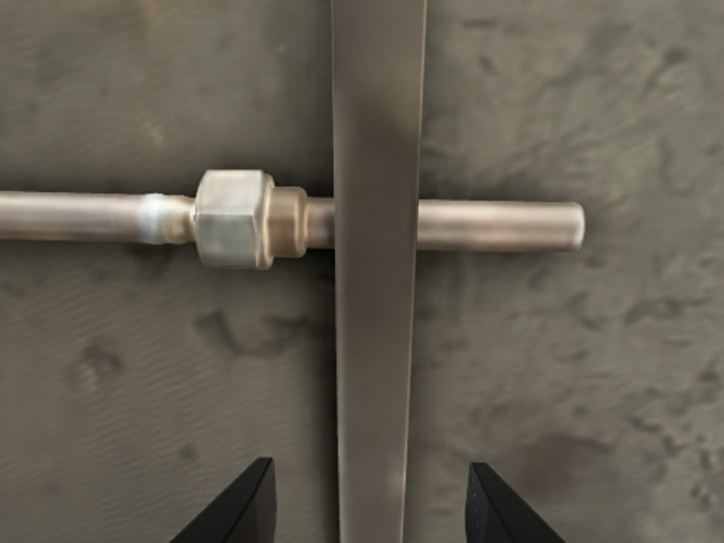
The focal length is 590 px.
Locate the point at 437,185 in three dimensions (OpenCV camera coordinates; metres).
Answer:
(0.021, -0.024, 0.166)

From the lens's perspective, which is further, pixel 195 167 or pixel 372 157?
pixel 195 167

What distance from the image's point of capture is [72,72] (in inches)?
6.34

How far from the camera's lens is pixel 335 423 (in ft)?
0.609

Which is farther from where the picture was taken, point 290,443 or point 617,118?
point 290,443

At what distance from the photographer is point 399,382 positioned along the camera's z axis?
0.162 metres

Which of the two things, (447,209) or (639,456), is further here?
(639,456)

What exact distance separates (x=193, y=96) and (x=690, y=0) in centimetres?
13.2

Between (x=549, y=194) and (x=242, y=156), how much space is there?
0.086 metres

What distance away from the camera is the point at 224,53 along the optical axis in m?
0.159

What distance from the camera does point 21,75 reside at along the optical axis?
162 millimetres

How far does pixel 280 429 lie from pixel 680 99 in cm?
14.9

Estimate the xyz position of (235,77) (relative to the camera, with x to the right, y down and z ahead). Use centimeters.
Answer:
(-3.4, -5.2, 16.0)

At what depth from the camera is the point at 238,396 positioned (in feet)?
0.605

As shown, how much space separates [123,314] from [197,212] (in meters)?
0.055

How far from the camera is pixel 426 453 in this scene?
18.7 cm

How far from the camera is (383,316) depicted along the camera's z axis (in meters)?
0.155
